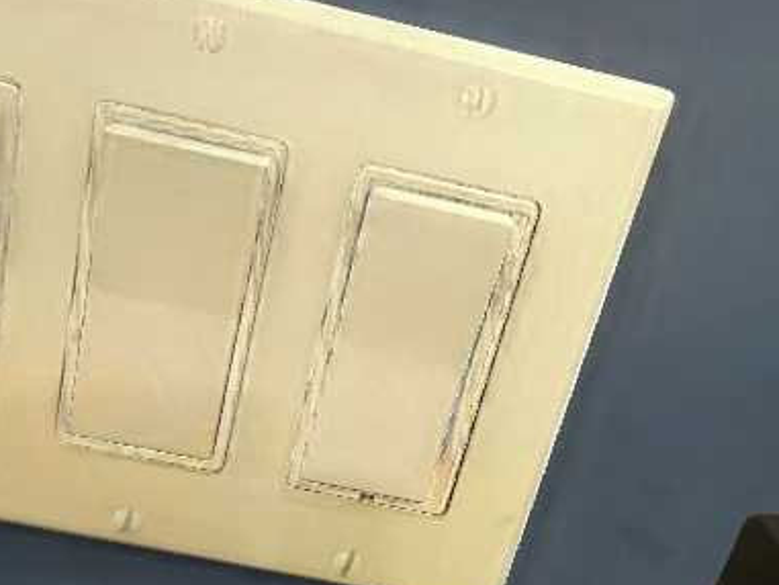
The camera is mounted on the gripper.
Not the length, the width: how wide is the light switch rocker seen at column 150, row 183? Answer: 2.8 centimetres
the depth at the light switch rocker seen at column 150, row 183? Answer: 13.0 centimetres
